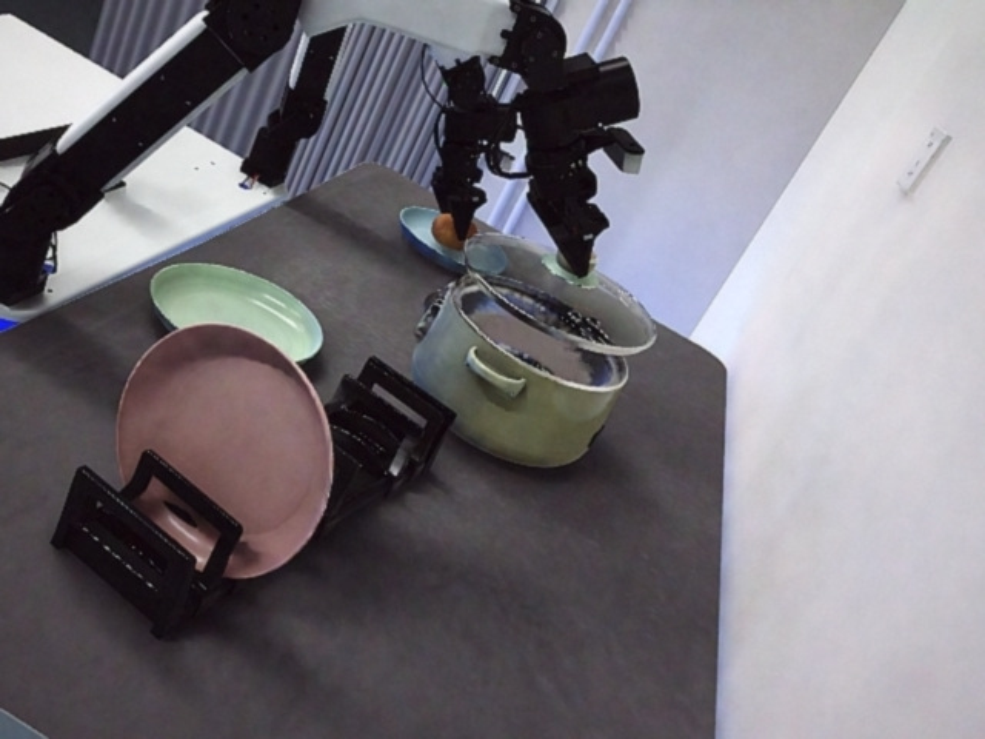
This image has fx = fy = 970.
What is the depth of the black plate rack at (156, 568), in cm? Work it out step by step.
Real span: about 14.0 cm
Edge pixels: (75, 471), (216, 597)
Span in pixels = sqrt((216 - 75)^2 + (597 - 471)^2) = 189 px
Depth = focal length * real span / span in pixels = 970 * 14.0 / 189 = 71.9 cm
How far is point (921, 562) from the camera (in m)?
0.712
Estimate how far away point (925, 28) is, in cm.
176.2
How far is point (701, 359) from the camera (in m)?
1.757
